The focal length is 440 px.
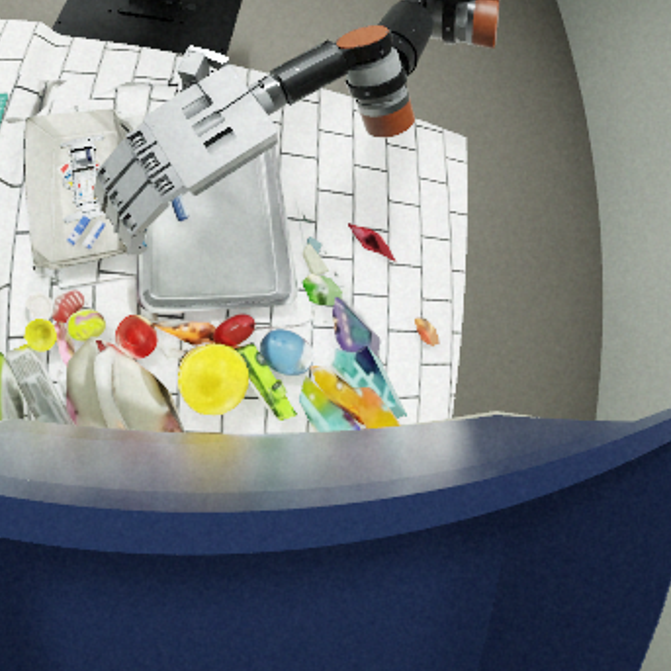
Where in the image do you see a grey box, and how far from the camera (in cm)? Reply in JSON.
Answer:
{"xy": [53, 130], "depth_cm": 51.3}

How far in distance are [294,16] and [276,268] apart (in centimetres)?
141.4

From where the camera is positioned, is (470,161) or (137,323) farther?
(470,161)

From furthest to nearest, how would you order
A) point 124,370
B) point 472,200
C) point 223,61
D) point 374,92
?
point 472,200, point 124,370, point 374,92, point 223,61

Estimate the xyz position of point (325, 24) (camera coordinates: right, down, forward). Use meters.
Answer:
(-0.010, -1.275, 1.478)

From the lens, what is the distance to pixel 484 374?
167.9 cm

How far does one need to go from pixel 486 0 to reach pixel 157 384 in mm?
743

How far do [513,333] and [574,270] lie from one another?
0.542m

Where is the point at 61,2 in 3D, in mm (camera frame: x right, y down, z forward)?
(-1044, -1254, 1077)

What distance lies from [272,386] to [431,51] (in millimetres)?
1802

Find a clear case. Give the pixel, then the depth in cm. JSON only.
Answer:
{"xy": [40, 378], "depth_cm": 49.8}

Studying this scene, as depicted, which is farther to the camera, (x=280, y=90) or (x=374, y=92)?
(x=374, y=92)

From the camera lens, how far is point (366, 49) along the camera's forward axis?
40.4cm

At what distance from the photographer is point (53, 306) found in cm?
53.4

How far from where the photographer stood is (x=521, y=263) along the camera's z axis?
69.93 inches

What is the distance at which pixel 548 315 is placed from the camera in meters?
1.831

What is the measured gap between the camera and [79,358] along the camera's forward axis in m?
0.515

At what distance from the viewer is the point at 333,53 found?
0.401 metres

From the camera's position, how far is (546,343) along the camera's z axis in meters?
1.820
